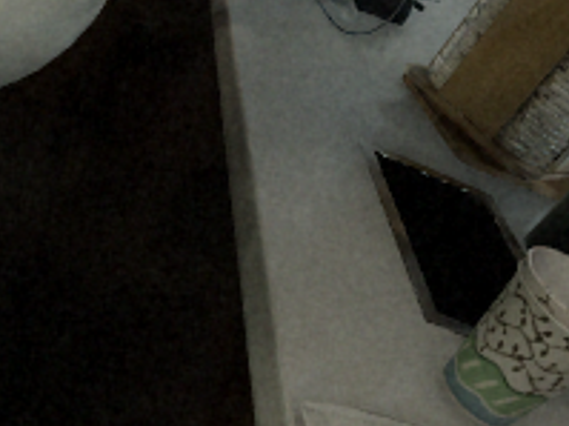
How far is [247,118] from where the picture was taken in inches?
33.72

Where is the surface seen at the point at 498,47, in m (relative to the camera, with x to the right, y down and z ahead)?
(0.258, -0.210, 1.066)

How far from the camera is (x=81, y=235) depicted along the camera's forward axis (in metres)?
1.456

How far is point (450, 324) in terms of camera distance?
0.761 m

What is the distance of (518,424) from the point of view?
70.6 cm

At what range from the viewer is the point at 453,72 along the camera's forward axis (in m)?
1.106

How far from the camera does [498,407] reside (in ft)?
2.169

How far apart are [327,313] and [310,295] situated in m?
0.018

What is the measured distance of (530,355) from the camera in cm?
63.0

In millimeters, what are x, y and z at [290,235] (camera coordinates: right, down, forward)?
(1, 18, 729)

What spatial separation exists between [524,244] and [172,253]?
389 millimetres

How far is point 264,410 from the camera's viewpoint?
59.6 cm

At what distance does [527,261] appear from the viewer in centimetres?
63.1

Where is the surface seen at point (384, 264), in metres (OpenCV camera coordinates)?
(0.084, 0.043, 0.781)
